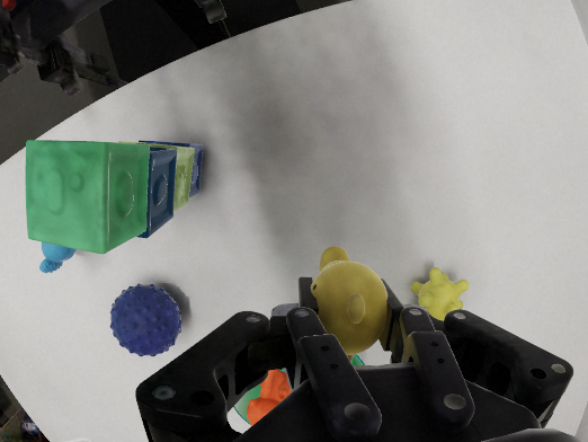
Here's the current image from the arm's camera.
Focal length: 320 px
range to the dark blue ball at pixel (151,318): 299 mm
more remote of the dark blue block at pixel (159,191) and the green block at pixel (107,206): the dark blue block
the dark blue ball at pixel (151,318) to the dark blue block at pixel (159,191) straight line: 165 mm
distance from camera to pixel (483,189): 354 mm
